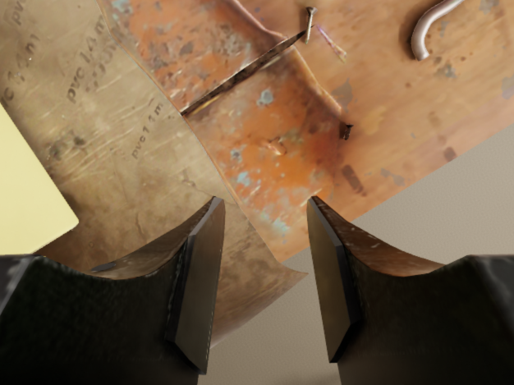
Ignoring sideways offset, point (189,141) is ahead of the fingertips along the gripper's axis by 0.096 m.
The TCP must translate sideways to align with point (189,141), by 0.060 m to the left.
